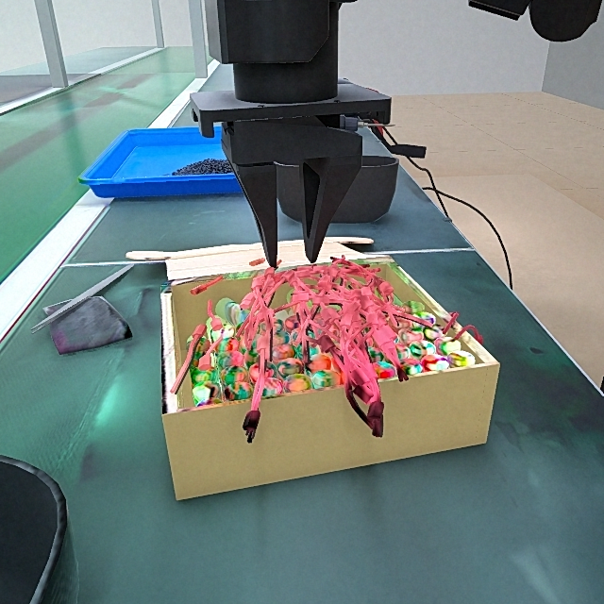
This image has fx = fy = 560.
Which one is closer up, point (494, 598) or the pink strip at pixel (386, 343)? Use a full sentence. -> Looking at point (494, 598) and the pink strip at pixel (386, 343), what sits nearer the lens is point (494, 598).
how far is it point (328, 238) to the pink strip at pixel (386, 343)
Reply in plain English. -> Straight-line distance, point (328, 238) to the pink strip at pixel (386, 343): 307 mm.
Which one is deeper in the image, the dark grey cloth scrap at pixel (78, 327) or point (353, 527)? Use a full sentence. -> Comparing how far point (353, 527) and the dark grey cloth scrap at pixel (78, 327) are from the camera, the farther is the dark grey cloth scrap at pixel (78, 327).
